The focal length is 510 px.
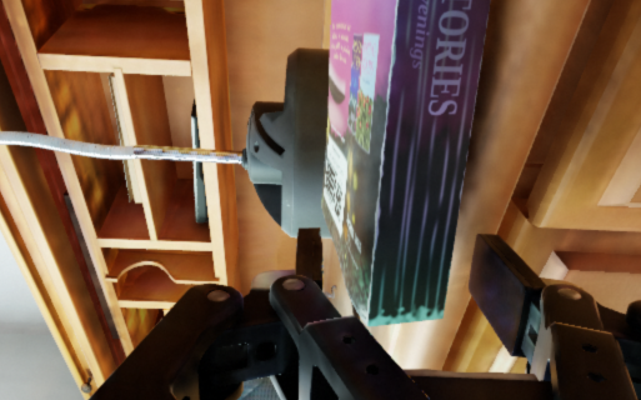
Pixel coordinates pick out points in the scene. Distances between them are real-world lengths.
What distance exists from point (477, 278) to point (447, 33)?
78 millimetres

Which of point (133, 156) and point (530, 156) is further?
point (133, 156)

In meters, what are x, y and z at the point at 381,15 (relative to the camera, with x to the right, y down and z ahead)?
(0.016, -0.048, 0.132)

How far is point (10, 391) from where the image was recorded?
1060mm

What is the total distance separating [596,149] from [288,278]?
102mm

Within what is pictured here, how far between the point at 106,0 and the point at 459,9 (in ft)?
1.964

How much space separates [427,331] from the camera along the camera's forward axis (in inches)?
8.37

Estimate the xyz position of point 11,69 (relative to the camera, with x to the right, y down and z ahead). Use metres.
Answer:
(-0.341, -0.144, 0.546)

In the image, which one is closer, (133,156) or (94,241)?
(133,156)

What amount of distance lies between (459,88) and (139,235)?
63.6 cm

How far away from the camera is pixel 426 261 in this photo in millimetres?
152

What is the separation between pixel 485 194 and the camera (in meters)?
0.163

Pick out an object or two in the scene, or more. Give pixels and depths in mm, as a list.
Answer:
- book (399, 59): 129 mm
- desk lamp (300, 159): 368 mm

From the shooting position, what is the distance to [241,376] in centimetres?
11.9

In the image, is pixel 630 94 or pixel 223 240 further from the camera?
pixel 223 240

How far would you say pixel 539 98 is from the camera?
14.2 cm

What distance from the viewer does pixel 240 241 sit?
891 mm

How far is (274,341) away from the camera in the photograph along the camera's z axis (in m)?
0.119
